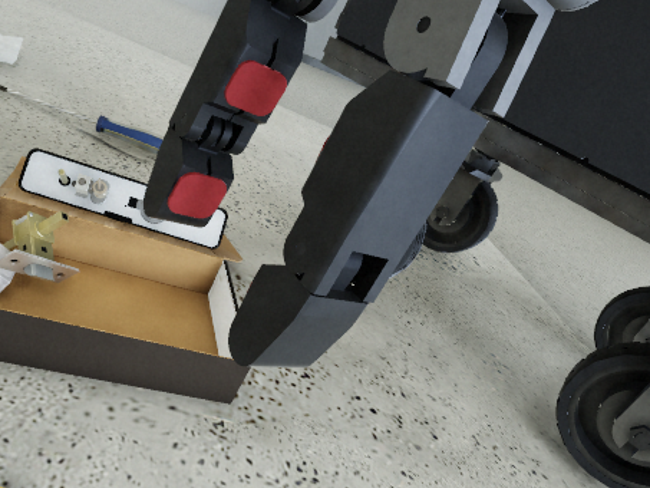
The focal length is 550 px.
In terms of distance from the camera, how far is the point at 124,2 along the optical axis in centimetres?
186.7

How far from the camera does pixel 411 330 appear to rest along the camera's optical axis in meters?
0.655

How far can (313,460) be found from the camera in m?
0.389

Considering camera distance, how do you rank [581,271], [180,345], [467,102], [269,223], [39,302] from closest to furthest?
[467,102], [39,302], [180,345], [269,223], [581,271]

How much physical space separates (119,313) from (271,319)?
0.230m

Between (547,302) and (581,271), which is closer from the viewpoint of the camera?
(547,302)

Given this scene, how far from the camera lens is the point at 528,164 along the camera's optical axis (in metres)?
0.478

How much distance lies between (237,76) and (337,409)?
0.938ft

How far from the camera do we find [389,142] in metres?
0.208

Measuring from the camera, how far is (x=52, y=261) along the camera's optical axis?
37.9cm

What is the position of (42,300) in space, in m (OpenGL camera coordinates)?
(-0.214, -0.043, -0.384)

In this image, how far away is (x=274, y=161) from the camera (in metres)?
1.005

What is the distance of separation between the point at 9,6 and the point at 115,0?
0.778 m

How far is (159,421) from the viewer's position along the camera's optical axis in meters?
0.347

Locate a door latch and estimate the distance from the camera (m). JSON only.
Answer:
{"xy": [32, 238], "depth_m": 0.375}

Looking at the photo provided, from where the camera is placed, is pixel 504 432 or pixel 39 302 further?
pixel 504 432

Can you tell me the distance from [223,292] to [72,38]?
3.022 ft

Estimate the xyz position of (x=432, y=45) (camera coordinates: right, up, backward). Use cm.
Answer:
(3.6, 6.9, -20.2)
